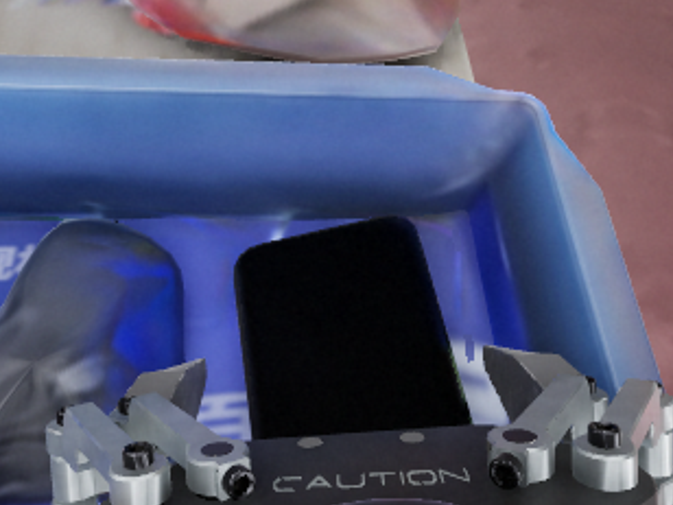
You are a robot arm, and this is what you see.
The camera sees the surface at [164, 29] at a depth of 33.8 cm.
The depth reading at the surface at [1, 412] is 21.1 cm.
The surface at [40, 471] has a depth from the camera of 22.3 cm.
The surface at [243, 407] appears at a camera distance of 25.6 cm.
